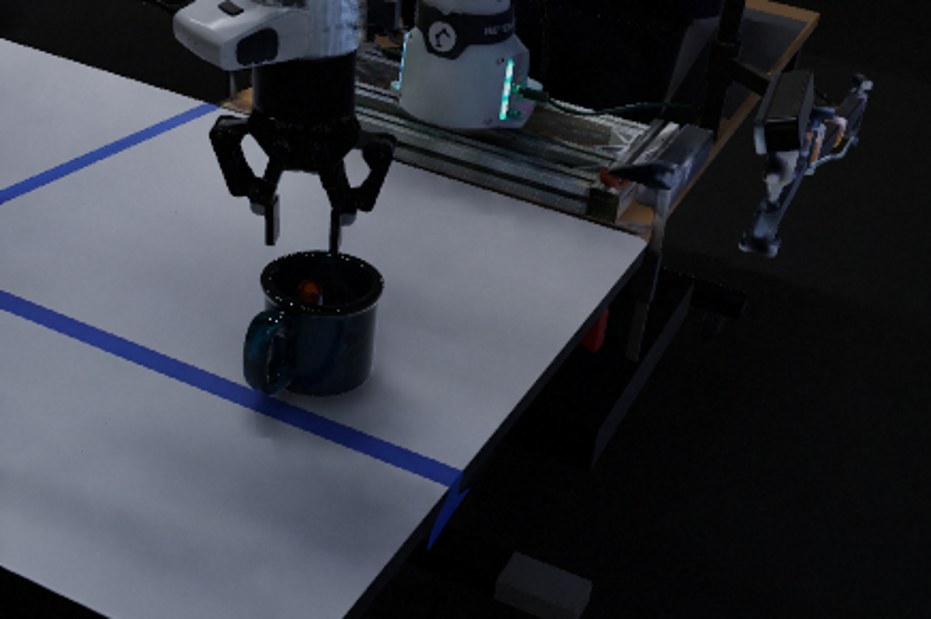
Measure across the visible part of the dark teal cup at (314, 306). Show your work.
True size: about 13.1 cm
Edge pixels: (303, 394), (322, 249)
Apparent size = sqrt((322 - 303)^2 + (394 - 249)^2) = 146 px
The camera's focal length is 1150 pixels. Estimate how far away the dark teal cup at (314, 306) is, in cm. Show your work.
Depth = focal length * true size / apparent size = 1150 * 13.1 / 146 = 103.2 cm
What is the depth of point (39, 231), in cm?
116.7
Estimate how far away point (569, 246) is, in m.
1.304
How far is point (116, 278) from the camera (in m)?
1.110
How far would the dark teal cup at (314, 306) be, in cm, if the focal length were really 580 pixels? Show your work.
Depth = focal length * true size / apparent size = 580 * 13.1 / 146 = 52.0 cm
